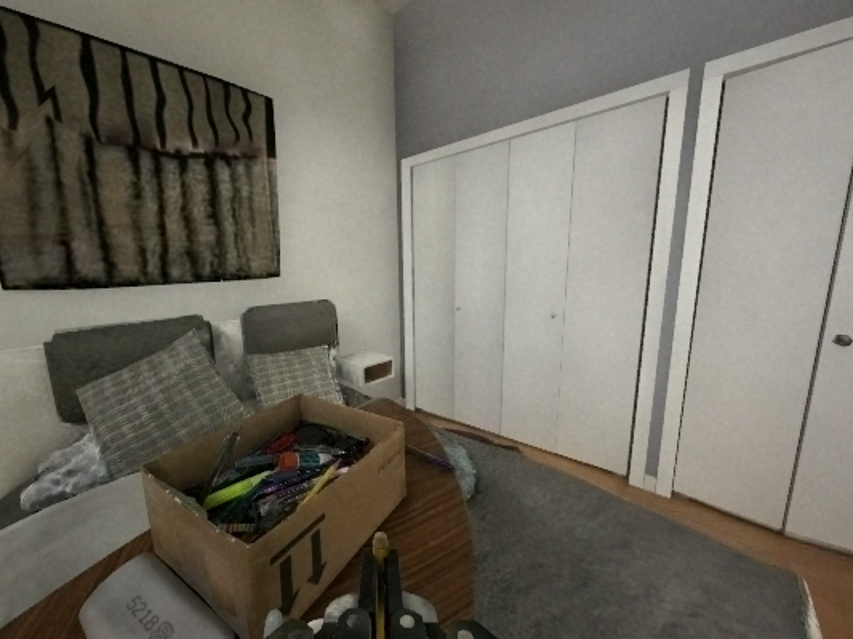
The sideways correction needed to align the end effector with the pen at (228,446) is 173 mm to the left.
Laterally, the sunglasses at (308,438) lie away from the gripper tips by 110 mm to the left.
The approach-axis offset between the TCP and the sunglasses is 354 mm.
Along the camera's viewing axis, the pen at (228,446) is 375 mm out.
